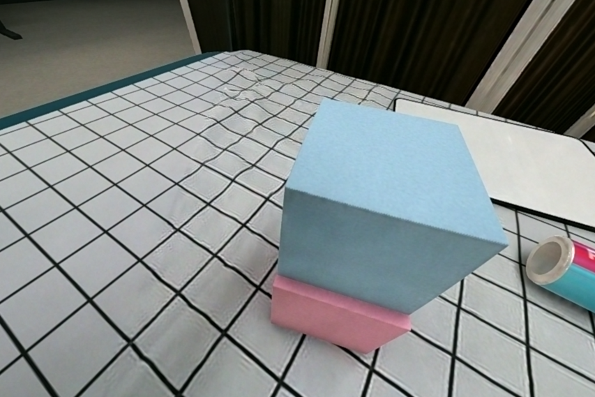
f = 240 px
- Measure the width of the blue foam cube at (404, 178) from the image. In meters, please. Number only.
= 0.070
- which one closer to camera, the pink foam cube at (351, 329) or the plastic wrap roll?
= pink foam cube
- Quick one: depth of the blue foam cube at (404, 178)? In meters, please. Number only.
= 0.087
